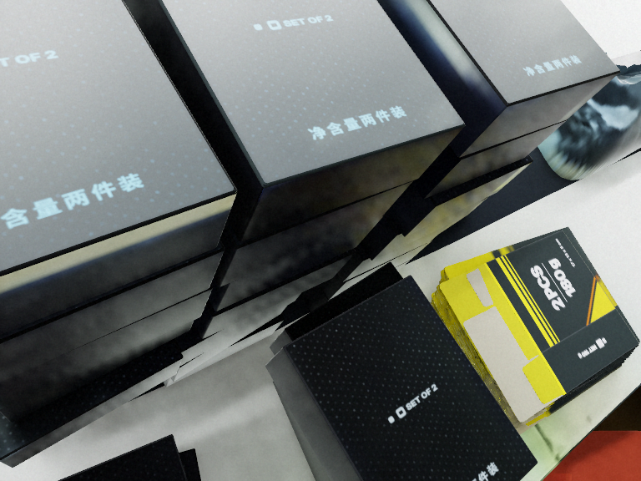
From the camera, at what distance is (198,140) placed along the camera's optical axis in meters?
0.219

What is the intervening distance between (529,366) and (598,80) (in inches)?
15.13

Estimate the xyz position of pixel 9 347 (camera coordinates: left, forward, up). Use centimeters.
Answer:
(13.1, 21.7, -4.5)

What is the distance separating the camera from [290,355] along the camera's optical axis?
35.8cm

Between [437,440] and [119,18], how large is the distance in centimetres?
32.6

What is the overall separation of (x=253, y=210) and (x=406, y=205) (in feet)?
0.694

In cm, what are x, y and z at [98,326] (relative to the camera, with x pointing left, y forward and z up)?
(10.9, 25.4, -4.2)

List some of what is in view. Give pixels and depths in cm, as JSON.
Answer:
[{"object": "stacked box", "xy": [465, 169], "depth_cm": 37.9}, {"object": "black product box", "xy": [367, 393], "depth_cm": 36.4}]

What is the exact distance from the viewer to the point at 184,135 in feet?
0.714

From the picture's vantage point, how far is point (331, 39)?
0.277 meters

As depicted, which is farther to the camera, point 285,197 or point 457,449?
point 457,449

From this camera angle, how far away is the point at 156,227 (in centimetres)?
20.2

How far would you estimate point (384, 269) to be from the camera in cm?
48.3

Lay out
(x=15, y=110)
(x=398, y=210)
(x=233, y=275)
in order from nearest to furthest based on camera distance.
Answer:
(x=15, y=110) → (x=233, y=275) → (x=398, y=210)

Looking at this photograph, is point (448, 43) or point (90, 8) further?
point (448, 43)

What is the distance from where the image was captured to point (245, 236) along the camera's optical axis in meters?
0.261

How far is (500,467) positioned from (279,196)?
10.71 inches

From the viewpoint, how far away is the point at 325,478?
50.6cm
